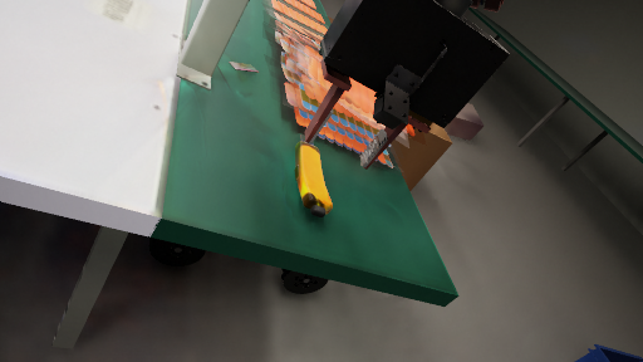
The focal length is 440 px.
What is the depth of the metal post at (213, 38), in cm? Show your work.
Real size ≈ 5.1 cm
Edge pixels: (190, 28), (227, 44)
Apparent size = √((227 - 190)² + (44 - 28)²) = 40 px
Depth = focal length × real size / apparent size = 440 × 5.1 / 40 = 56.1 cm
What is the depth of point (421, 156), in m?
2.026
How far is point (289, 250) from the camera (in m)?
0.400
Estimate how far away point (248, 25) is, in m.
0.759
